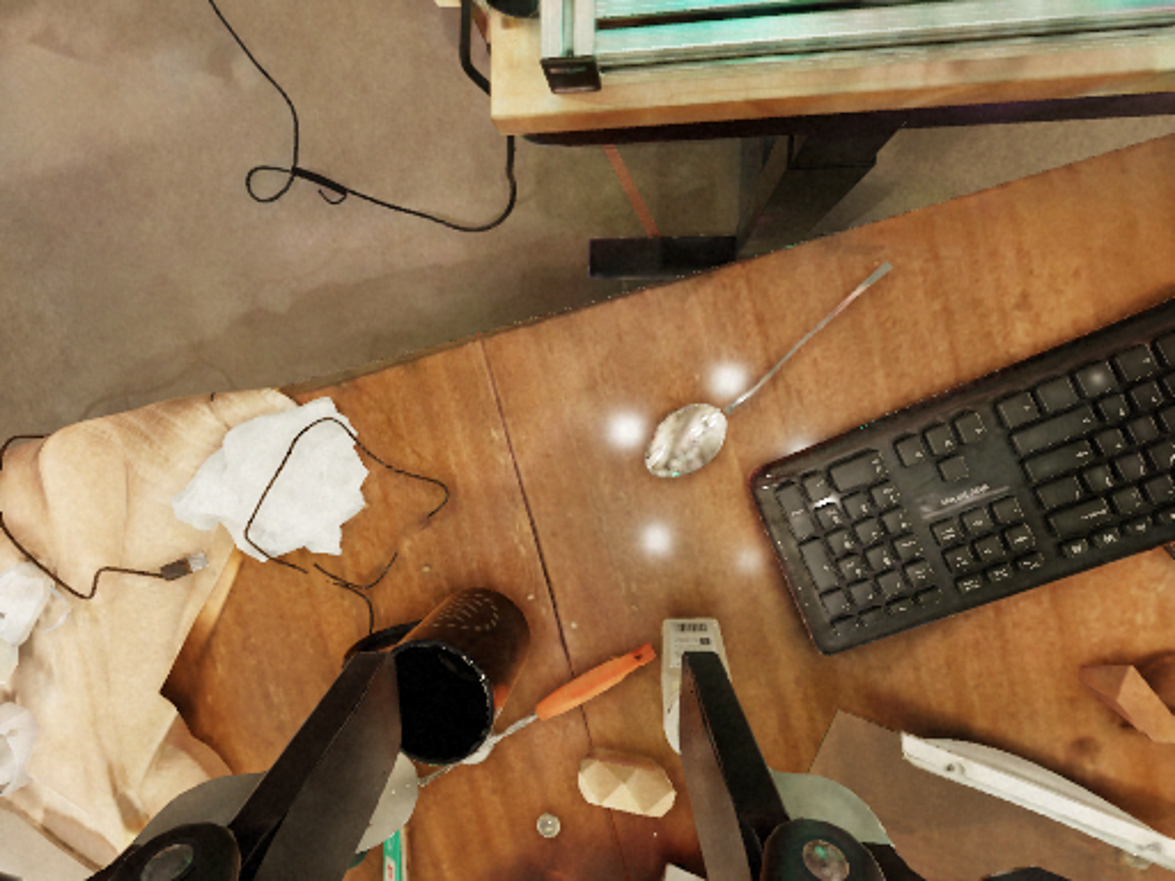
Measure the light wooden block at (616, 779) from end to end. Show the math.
True span ≈ 7.2 cm
Opposite edges: (578, 773), (674, 790)
Apparent span = √((674 − 578)² + (790 − 773)²) = 97 px
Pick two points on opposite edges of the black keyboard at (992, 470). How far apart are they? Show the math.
True span ≈ 14.2 cm
Opposite edges: (958, 385), (1040, 587)
Apparent span = √((1040 − 958)² + (587 − 385)²) = 218 px
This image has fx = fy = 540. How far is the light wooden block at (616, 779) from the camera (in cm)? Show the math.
Distance from the camera = focal length × true span / apparent span = 540 × 7.2 / 97 = 40.1 cm
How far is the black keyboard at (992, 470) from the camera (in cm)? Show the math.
Distance from the camera = focal length × true span / apparent span = 540 × 14.2 / 218 = 35.2 cm
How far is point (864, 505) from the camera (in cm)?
36.4
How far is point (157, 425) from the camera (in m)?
0.456
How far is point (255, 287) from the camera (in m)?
1.276
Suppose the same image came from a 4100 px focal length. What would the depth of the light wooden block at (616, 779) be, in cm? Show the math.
Distance from the camera = focal length × true span / apparent span = 4100 × 7.2 / 97 = 304.3 cm
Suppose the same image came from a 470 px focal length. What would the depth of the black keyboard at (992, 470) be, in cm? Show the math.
Distance from the camera = focal length × true span / apparent span = 470 × 14.2 / 218 = 30.6 cm
